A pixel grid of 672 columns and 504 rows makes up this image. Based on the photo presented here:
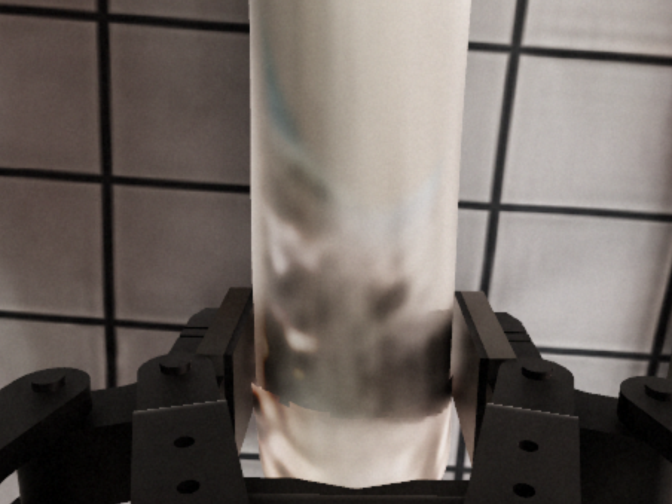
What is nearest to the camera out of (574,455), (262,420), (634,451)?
(574,455)

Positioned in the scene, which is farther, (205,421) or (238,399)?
(238,399)

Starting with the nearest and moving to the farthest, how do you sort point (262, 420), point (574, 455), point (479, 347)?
point (574, 455) < point (479, 347) < point (262, 420)

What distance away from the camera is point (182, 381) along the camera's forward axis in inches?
4.38

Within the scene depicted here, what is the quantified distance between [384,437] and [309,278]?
0.036 metres

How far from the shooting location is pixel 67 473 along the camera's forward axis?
0.109m

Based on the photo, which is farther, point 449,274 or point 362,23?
point 449,274

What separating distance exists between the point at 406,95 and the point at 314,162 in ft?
0.064

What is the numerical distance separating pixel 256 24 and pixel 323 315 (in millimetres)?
54

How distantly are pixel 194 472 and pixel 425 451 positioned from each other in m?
0.074

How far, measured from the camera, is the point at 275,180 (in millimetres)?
127

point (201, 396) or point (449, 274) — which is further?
point (449, 274)

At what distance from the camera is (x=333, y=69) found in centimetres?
11.6

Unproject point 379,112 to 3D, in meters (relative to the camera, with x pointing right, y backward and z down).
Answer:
(0.007, -0.117, -0.024)

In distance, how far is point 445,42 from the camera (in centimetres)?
11.9

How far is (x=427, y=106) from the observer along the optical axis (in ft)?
0.395

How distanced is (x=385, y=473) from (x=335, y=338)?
0.103 feet

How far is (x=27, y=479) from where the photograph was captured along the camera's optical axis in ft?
0.357

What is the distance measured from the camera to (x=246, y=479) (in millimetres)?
91

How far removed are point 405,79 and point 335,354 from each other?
0.052m

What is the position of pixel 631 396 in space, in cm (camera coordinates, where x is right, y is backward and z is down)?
(4.5, -10.7, 2.2)

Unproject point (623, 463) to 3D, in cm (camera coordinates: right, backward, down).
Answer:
(4.4, -10.7, 3.2)

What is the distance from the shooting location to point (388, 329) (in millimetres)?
130
